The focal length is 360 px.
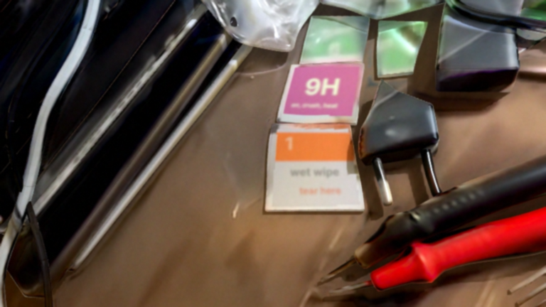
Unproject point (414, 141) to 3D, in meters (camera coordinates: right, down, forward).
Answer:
(0.051, -0.005, 0.131)

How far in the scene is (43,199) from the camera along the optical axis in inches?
6.52

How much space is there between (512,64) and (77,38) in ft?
0.51

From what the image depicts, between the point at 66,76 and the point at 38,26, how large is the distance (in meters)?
0.03

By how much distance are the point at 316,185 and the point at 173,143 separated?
0.268ft

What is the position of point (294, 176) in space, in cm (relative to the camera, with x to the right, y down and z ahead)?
(0.9, 1.0, 15.5)

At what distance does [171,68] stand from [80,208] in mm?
80

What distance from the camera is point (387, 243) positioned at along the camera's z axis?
12.3cm

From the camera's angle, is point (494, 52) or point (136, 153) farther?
point (136, 153)

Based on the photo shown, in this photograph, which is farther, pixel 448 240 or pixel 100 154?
pixel 100 154

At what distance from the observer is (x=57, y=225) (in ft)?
0.56

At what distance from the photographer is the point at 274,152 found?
0.16 metres

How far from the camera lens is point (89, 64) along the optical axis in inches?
5.87

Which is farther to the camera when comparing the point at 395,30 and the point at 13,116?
the point at 395,30

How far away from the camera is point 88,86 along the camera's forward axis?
0.15m

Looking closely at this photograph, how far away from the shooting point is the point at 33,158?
5.43 inches

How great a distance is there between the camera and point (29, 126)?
0.14 meters
